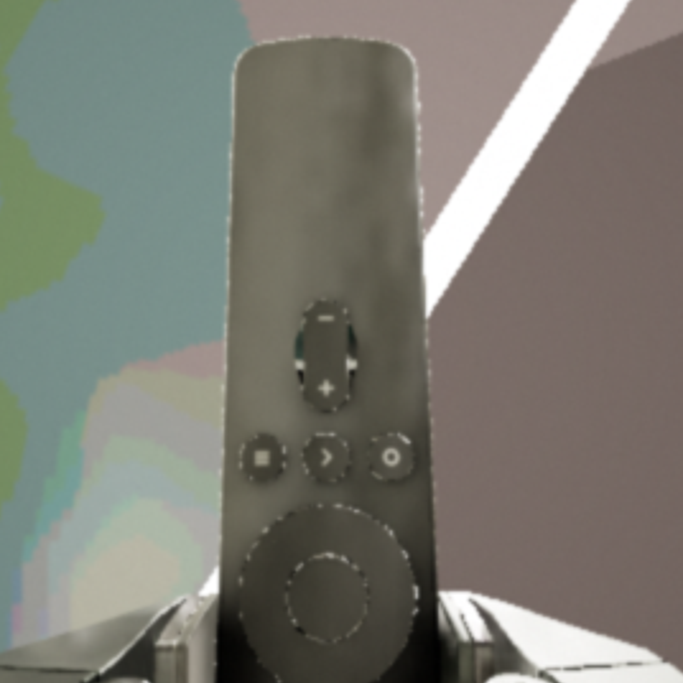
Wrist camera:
Relative to the camera, is the point at (398, 161) farther off than the point at (299, 610)?
Options: No | Yes
Yes
the depth at the point at (228, 536)?
Options: 4.4 cm | 11.2 cm | 7.0 cm | 2.8 cm
11.2 cm
How far are the point at (398, 161) and the point at (228, 536) from each other?
Options: 15.5 cm | 7.5 cm
7.5 cm
From the camera's point of view, is the point at (398, 442) more than 8.8 cm away?
Options: No | Yes
Yes
At what distance from the camera does the point at (294, 513) appear?
Options: 11.0 cm | 3.0 cm | 4.7 cm | 7.2 cm
11.0 cm
Please report the distance between the lens and the point at (261, 182).
Options: 12.5 cm | 6.2 cm | 25.2 cm | 50.9 cm
12.5 cm
From the camera, how far is the point at (426, 625)?
Options: 2.8 cm | 10.9 cm | 5.6 cm
10.9 cm
